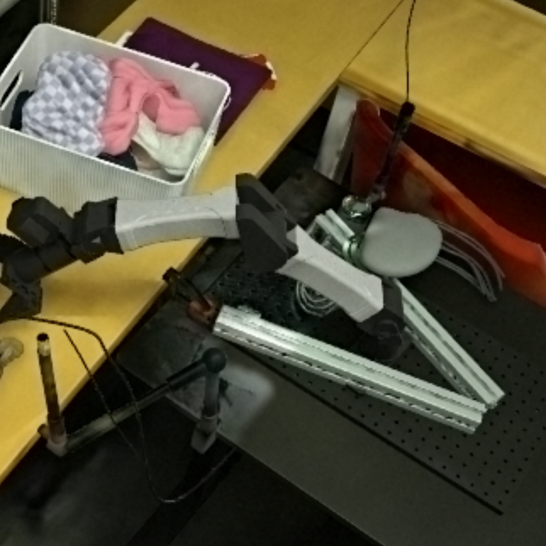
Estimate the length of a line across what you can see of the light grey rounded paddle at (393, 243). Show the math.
True size: about 15.0 cm
Edges: (351, 235), (437, 252)
Size in pixels = sqrt((437 - 351)^2 + (252 - 235)^2) = 88 px
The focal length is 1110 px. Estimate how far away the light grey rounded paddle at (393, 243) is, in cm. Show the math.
Distance from the camera = focal length * true size / size in pixels = 1110 * 15.0 / 88 = 189.2 cm
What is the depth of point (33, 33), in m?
2.04
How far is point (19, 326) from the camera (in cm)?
187.1
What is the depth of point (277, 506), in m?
2.59
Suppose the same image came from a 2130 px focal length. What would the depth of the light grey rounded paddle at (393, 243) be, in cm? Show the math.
Distance from the camera = focal length * true size / size in pixels = 2130 * 15.0 / 88 = 363.1 cm
